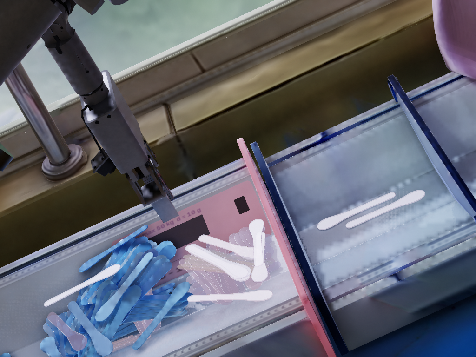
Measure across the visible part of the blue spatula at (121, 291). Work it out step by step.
Real size ≈ 11.9 cm
Edges: (97, 321), (153, 255)
Size in pixels = √((153 − 97)² + (321 − 255)²) = 87 px
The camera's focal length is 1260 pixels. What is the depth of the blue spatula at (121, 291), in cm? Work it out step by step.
Depth = focal length × real size / size in pixels = 1260 × 11.9 / 87 = 172.3 cm
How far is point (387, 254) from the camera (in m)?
1.670
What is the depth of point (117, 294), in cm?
168.8
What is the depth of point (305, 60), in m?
1.954
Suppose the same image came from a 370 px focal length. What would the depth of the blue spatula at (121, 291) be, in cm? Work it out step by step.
Depth = focal length × real size / size in pixels = 370 × 11.9 / 87 = 50.6 cm
